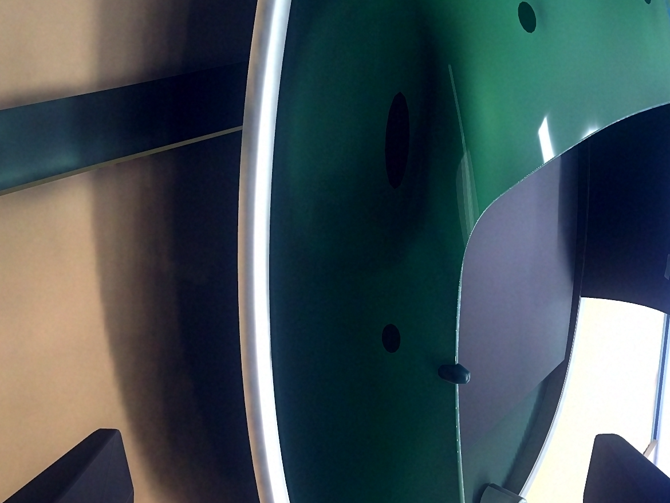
Input: Of the two, point x=196, y=193 and point x=661, y=491, which one is farther back?
Output: point x=196, y=193
Input: Depth to point x=574, y=477, please. I need it in millimeters. Just the number.
Output: 374
Input: Of point x=161, y=181 and point x=496, y=42, which one is farther from the camera?
Output: point x=161, y=181
Input: Estimate how far point x=467, y=350 lies from point x=661, y=491 in the physical scene. I need it in millimeters. Just the number.
Output: 110
Input: Tell me the distance from the camera to point x=467, y=350. I need it in millimeters. Just the number.
Output: 197
Input: Find the depth of point x=80, y=239. I need it in millimeters. Just the number.
Output: 142
